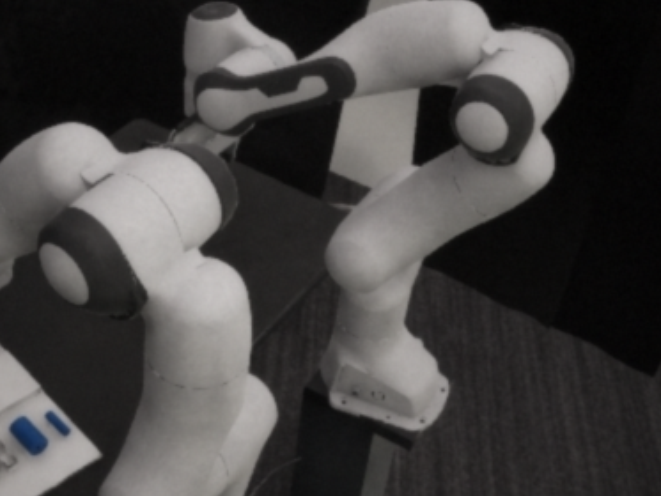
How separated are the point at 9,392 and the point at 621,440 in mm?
1674

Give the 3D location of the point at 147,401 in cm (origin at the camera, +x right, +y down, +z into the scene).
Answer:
(-19.3, 16.2, 106.1)

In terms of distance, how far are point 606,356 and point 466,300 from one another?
42.7 cm

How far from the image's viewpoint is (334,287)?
2.986m

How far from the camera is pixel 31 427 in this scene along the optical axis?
61.47 inches

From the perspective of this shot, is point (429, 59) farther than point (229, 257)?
No

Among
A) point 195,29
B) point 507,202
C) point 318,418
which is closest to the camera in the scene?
point 507,202

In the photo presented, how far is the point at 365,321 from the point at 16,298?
2.194 feet

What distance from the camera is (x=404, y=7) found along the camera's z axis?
1.284 meters

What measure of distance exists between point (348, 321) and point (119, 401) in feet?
1.341

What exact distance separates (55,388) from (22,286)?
0.849ft

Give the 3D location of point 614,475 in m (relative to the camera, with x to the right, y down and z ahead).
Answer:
(0.719, 0.578, 2.581)

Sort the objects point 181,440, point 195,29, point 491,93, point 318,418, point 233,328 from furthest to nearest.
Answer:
point 318,418
point 195,29
point 491,93
point 181,440
point 233,328

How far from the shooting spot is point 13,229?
3.465ft

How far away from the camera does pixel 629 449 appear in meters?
2.650

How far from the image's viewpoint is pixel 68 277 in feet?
2.996

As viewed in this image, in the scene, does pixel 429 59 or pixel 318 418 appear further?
pixel 318 418

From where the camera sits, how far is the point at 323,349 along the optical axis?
9.184ft

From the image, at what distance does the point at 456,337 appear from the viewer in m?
2.885

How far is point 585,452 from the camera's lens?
262.7 centimetres

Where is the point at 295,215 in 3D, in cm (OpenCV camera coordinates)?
(-7.3, -6.7, 206.3)

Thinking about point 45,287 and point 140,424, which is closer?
point 140,424

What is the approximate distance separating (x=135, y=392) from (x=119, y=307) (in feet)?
2.559
